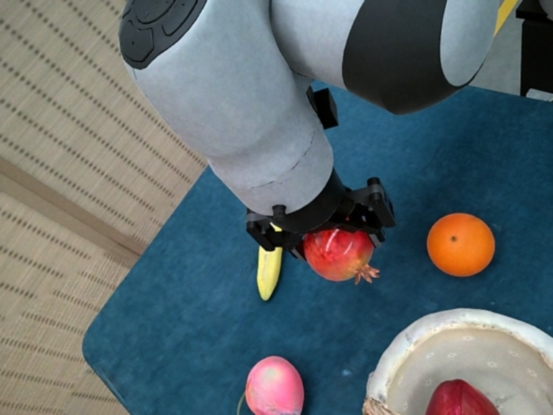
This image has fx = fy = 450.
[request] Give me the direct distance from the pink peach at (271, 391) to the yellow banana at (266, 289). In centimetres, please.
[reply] The direct distance between the pink peach at (271, 391) and the yellow banana at (266, 289) works out to 16.0 cm.
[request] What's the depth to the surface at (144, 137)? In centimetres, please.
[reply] The surface at (144, 137) has a depth from the camera of 110.8 cm.
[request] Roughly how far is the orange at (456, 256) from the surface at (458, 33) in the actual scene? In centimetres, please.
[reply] The vector from the orange at (456, 256) to the surface at (458, 33) has a length of 36.2 cm.
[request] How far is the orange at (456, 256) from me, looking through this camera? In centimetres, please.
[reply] The distance between the lens and the orange at (456, 256) is 53.6 cm.
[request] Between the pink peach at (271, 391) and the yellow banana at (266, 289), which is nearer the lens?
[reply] Out of the yellow banana at (266, 289) and the pink peach at (271, 391), closest to the camera is the pink peach.
